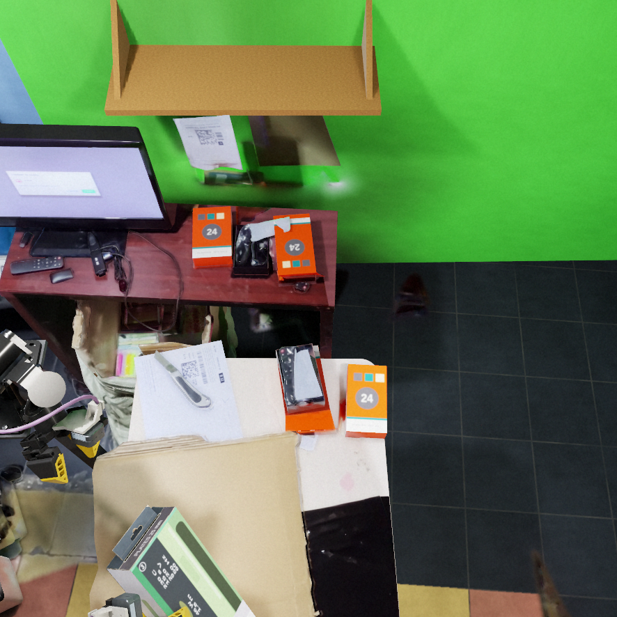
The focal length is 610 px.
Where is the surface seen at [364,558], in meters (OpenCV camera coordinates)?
(0.119, 0.531, 1.286)

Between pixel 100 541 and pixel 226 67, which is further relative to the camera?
pixel 226 67

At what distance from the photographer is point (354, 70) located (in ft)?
5.19

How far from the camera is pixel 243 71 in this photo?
1576 millimetres

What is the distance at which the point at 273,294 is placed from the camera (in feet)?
5.36

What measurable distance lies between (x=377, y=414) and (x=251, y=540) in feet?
1.27

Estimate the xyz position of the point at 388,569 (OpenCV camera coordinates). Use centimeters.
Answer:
(17.0, 55.0, 127.6)

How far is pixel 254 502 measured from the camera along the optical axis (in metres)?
1.33

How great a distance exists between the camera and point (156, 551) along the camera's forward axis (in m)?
1.00

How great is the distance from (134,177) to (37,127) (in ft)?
0.77

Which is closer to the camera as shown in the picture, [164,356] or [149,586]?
[149,586]

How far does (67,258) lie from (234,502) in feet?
2.71

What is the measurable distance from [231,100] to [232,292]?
486 mm

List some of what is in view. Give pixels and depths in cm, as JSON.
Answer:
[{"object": "closed orange box", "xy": [216, 237], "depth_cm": 167.0}, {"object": "white label sheet", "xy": [161, 406], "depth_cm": 144.2}, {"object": "television", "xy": [5, 167], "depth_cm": 147.8}, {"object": "black tv stick", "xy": [94, 246], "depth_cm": 167.3}]

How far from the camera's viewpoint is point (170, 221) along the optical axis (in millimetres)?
1746

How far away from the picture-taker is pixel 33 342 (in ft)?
4.23

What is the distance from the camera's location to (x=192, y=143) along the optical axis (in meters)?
1.60

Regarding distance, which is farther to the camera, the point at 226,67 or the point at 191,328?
the point at 191,328
